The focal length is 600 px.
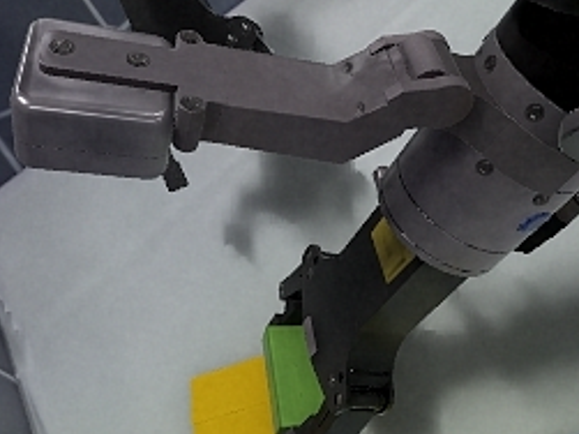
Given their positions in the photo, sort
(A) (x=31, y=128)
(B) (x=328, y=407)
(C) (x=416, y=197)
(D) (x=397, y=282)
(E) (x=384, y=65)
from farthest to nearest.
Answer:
(B) (x=328, y=407) → (D) (x=397, y=282) → (C) (x=416, y=197) → (E) (x=384, y=65) → (A) (x=31, y=128)

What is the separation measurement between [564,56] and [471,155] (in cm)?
4.0

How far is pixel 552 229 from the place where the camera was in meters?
0.252

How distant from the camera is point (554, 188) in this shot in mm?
186

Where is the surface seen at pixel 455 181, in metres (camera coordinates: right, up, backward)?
(0.055, 0.012, -0.198)

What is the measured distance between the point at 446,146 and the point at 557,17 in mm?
51

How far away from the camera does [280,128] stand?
0.176 m

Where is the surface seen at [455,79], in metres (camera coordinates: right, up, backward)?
(0.048, 0.039, -0.172)

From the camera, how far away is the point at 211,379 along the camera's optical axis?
1.229ft

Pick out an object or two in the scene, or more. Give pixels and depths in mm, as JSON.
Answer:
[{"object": "orange long block", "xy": [211, 393], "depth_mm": 369}]

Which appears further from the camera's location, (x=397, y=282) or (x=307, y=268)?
(x=307, y=268)

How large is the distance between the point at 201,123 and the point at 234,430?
23.6 centimetres

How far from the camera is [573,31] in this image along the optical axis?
162 millimetres

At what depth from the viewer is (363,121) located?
177 mm

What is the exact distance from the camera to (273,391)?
12.67 inches

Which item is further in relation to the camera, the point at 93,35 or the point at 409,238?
the point at 409,238

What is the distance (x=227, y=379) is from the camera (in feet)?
1.214

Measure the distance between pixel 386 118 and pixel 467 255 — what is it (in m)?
0.065
